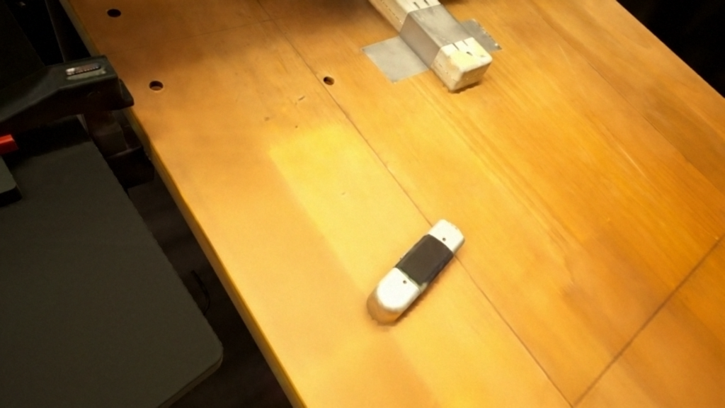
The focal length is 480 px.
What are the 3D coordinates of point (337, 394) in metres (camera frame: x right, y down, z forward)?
(-0.014, 0.108, 0.270)

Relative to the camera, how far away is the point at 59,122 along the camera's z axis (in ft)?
0.961

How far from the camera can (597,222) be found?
39.9 centimetres

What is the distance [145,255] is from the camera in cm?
26.6

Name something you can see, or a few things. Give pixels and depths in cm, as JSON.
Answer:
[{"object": "white power strip", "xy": [474, 62], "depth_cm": 42.0}]

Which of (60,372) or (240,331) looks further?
(240,331)

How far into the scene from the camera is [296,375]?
0.884 feet

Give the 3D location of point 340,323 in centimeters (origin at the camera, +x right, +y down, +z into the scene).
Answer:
(-1.3, 7.3, 29.2)

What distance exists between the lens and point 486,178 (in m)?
0.390

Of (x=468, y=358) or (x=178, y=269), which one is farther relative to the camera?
(x=178, y=269)

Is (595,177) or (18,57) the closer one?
(18,57)

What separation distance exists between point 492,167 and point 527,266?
0.090 m

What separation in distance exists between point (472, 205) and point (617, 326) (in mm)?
136

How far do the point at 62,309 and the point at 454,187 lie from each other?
0.269 m

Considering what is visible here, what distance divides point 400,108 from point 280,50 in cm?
11.1

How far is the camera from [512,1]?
0.545 meters

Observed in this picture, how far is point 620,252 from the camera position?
0.388 m

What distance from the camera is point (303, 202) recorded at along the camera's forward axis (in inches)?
12.98
